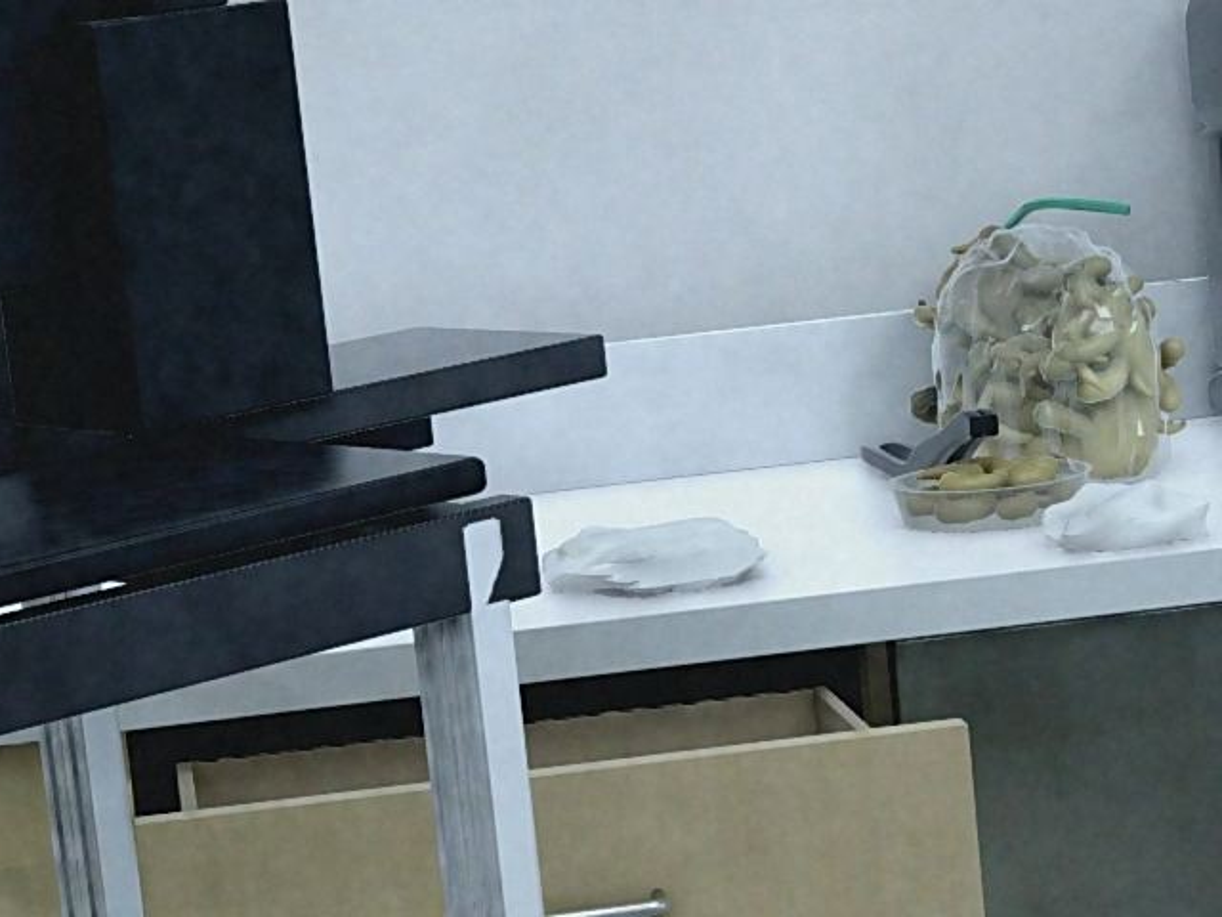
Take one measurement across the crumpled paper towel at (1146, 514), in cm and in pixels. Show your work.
Real size ~ 10.5 cm
Edges: (1041, 521), (1208, 510)
Size in pixels = sqrt((1208 - 1041)**2 + (521 - 510)**2) = 167 px
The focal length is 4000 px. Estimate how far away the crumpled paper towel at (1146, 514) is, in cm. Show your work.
Distance from the camera = focal length * real size / size in pixels = 4000 * 10.5 / 167 = 251.5 cm
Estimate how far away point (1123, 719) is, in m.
2.421
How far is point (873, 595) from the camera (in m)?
2.375
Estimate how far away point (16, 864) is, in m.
2.368
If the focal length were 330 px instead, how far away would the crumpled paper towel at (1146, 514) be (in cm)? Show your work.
Distance from the camera = focal length * real size / size in pixels = 330 * 10.5 / 167 = 20.7 cm
